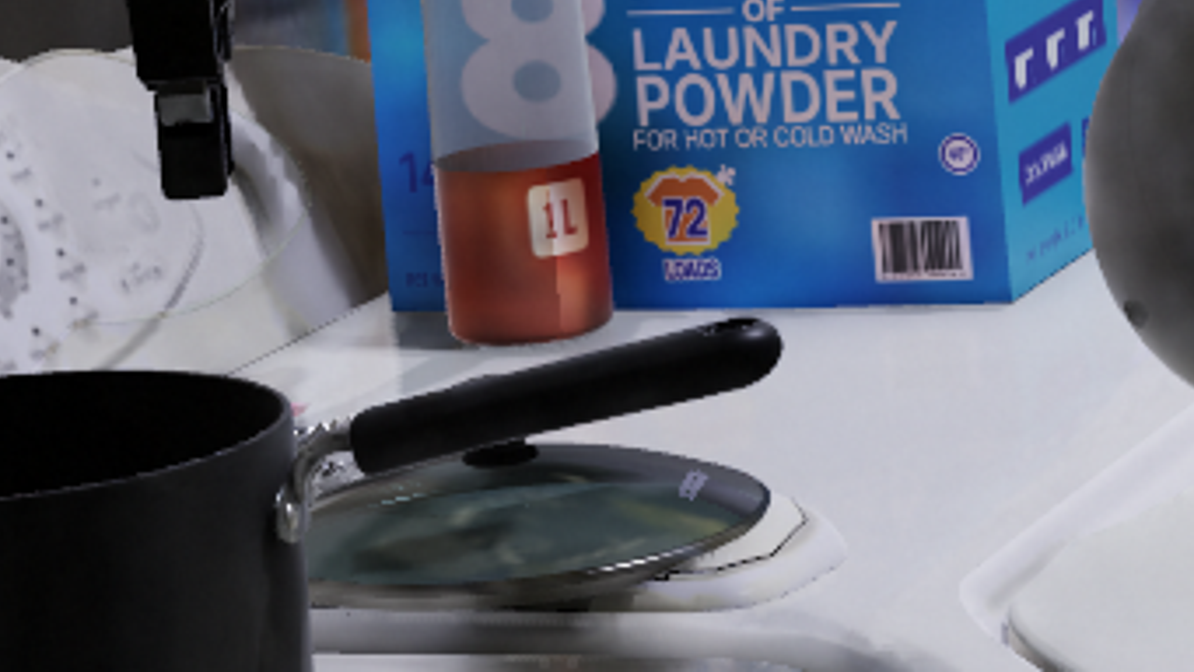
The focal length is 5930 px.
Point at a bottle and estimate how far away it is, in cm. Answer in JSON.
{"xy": [537, 215], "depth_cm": 246.2}
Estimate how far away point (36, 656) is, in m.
1.776
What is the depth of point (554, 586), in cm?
201.8
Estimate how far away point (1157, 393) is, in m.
2.298
